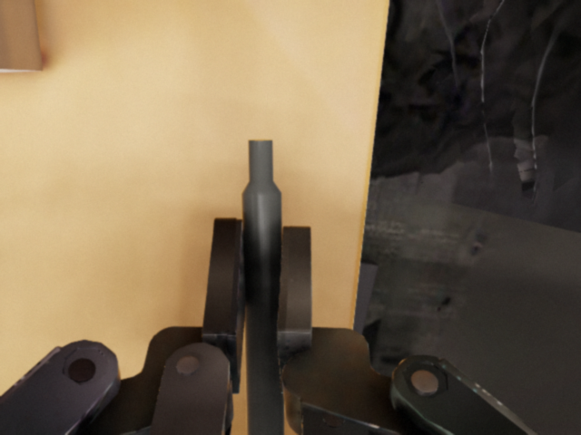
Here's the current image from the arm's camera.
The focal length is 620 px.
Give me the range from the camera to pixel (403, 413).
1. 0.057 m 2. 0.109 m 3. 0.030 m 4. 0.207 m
2. 0.109 m
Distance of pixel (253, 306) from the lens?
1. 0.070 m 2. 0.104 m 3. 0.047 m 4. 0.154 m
4. 0.154 m
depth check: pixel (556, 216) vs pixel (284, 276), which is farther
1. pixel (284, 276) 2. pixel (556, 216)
2. pixel (556, 216)
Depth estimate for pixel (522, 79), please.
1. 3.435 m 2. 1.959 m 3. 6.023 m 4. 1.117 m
4. 1.117 m
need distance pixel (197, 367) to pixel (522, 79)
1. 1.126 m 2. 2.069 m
1. 1.126 m
